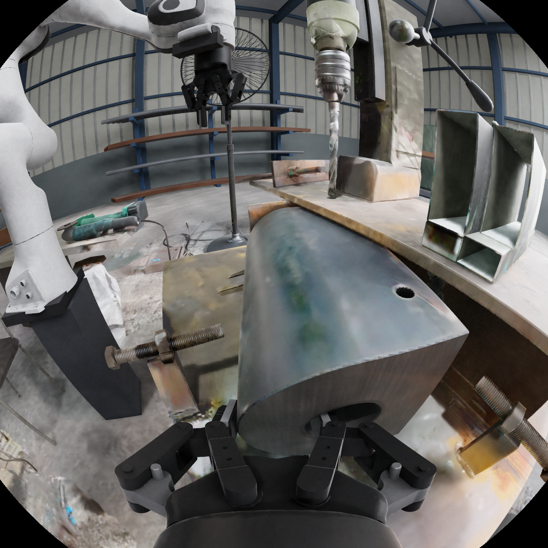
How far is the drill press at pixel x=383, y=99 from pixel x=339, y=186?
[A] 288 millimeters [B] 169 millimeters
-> B
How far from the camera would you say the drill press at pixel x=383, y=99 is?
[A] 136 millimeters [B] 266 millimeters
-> B
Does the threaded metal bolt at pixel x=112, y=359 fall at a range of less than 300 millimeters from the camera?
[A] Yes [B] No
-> A
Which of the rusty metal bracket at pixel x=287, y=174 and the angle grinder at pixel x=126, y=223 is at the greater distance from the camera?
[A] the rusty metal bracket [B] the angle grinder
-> B
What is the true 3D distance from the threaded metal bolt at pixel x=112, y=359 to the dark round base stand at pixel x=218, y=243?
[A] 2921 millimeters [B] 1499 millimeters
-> B
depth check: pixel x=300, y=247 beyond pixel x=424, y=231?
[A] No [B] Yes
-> B
